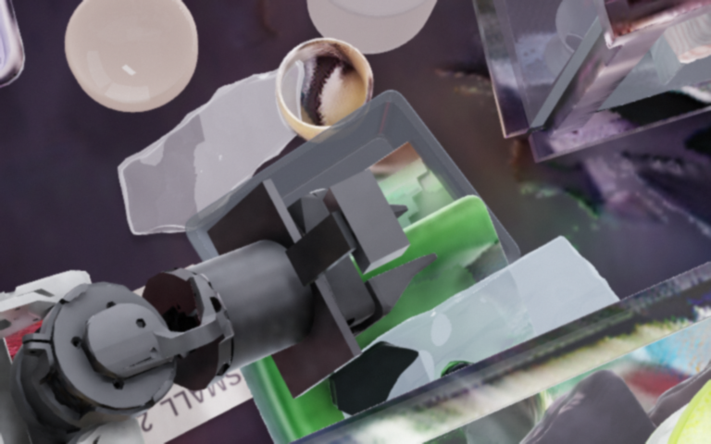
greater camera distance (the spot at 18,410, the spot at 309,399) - The spot at 309,399
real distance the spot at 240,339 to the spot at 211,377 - 0.9 in
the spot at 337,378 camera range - 41.9 in
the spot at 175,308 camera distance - 35.7 in
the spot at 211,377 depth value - 35.0 in
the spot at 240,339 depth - 35.0 in
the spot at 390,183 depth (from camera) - 44.3 in
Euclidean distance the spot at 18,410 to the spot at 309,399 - 9.9 in
